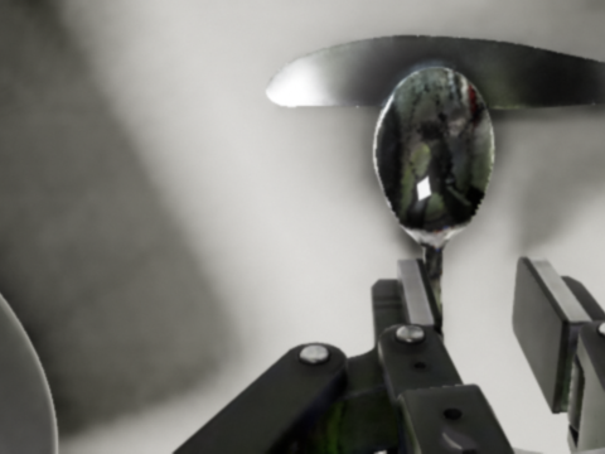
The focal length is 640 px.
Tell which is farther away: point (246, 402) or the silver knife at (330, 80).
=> silver knife at (330, 80)
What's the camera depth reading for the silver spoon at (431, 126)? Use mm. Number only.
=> 160
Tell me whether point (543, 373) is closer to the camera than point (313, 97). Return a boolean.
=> true
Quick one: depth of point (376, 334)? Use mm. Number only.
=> 132
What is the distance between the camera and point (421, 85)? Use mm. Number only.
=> 160
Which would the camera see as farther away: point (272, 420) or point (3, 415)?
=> point (3, 415)
